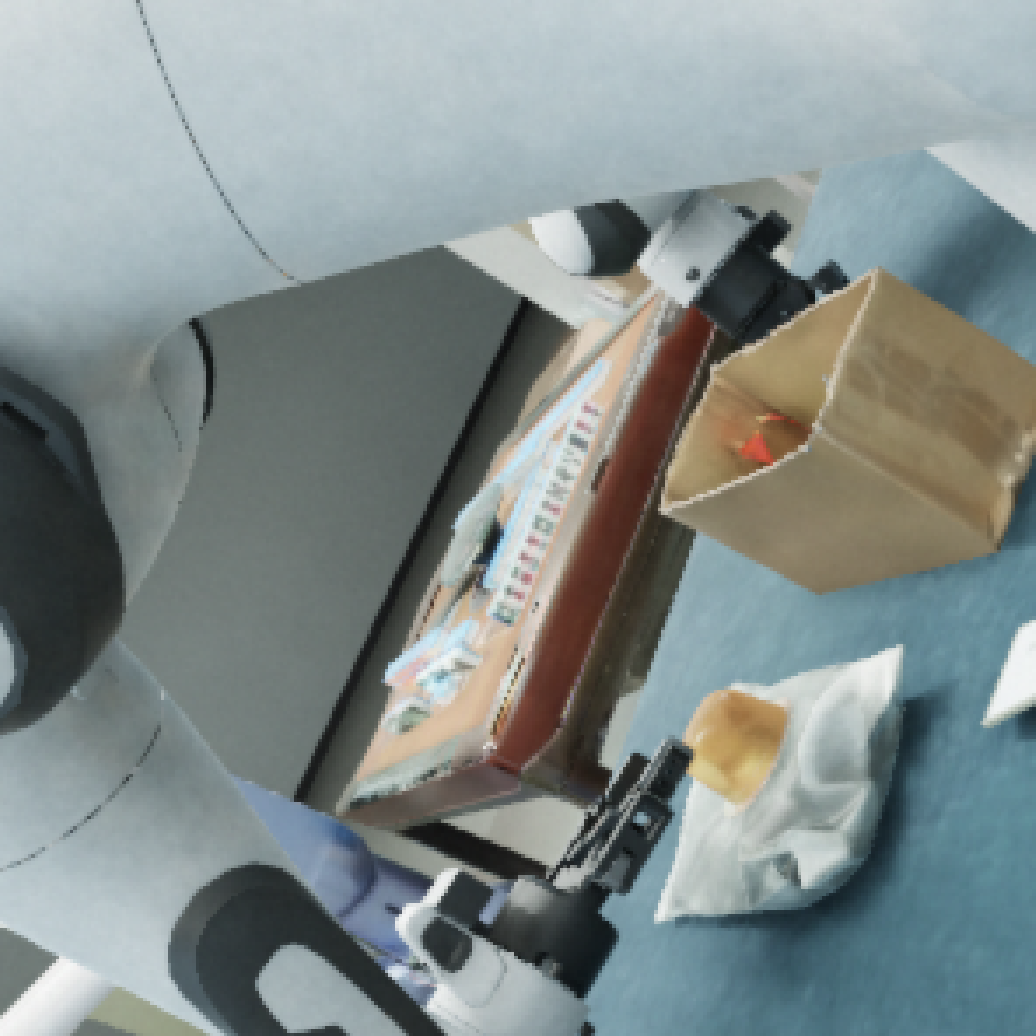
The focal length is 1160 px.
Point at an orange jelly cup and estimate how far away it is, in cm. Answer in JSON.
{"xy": [740, 726], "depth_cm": 76.2}
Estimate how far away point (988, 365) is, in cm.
75.4
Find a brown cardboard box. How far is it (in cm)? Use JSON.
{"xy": [876, 393], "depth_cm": 72.1}
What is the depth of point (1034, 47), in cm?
21.1
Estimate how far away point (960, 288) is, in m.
0.987
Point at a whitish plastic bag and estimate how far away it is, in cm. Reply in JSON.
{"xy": [852, 761], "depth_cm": 72.1}
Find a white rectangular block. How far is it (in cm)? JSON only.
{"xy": [1027, 659], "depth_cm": 66.2}
